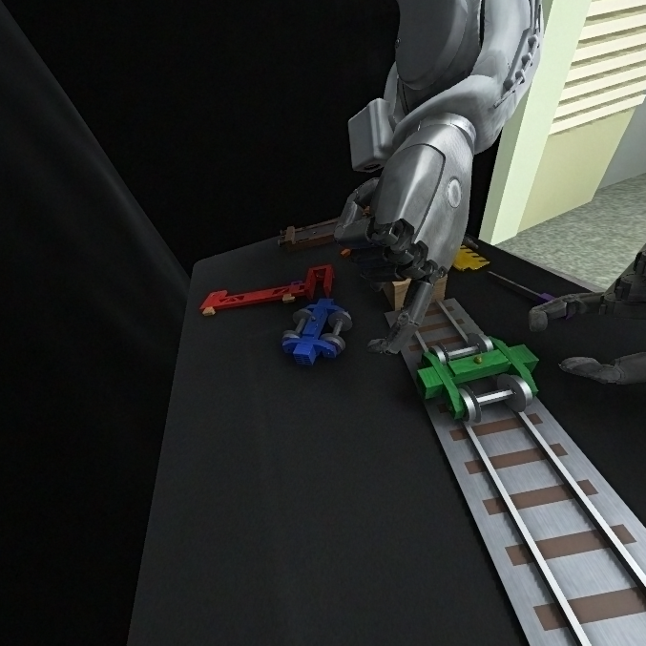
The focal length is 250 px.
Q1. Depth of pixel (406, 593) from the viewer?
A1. Approx. 17.4 cm

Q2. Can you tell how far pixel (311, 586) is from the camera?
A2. Approx. 18.8 cm

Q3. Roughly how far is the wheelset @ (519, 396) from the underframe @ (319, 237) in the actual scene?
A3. Approx. 50.4 cm

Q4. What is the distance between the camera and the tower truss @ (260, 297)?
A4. Approx. 46.8 cm

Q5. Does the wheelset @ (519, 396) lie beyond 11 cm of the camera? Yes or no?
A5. Yes

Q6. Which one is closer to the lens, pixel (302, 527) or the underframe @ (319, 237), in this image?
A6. Pixel (302, 527)

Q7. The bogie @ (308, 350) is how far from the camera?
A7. Approx. 32.0 cm

